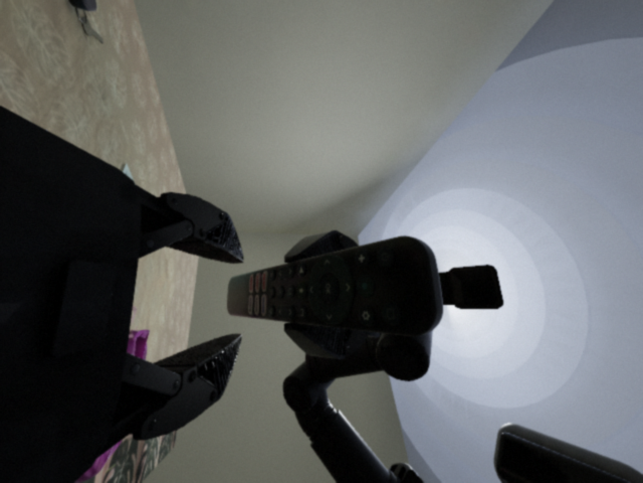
> Is the slim black remote @ (381,275) further away from the camera than the dark car key @ (80,4)? Answer yes or no.
No.
> What is the distance between the camera and point (323,324)? Tell me briefly.
The distance from the camera to point (323,324) is 4.6 inches.
> Can you tell how far point (410,358) is from the camera? Tell me briefly.
The distance between the lens and point (410,358) is 12.5 inches.
> The dark car key @ (80,4) to the slim black remote @ (381,275), how far? Answer in a sentence.
The segment joining the dark car key @ (80,4) and the slim black remote @ (381,275) has a length of 20.8 inches.
> Guess how far point (117,376) is from the lens. Tell me briefly.
Looking through the camera, point (117,376) is about 2.4 inches away.
